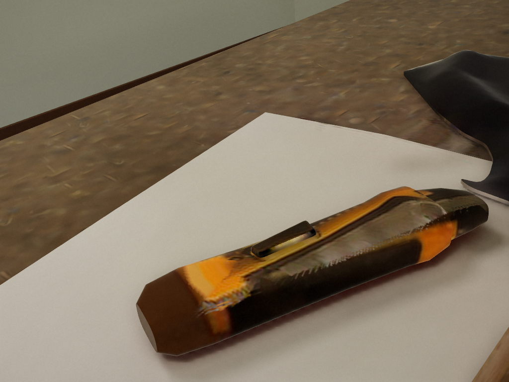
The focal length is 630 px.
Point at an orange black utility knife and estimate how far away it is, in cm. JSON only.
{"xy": [389, 237], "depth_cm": 25.0}
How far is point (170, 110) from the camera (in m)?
0.451
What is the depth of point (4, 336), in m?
0.248
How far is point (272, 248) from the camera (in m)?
0.245
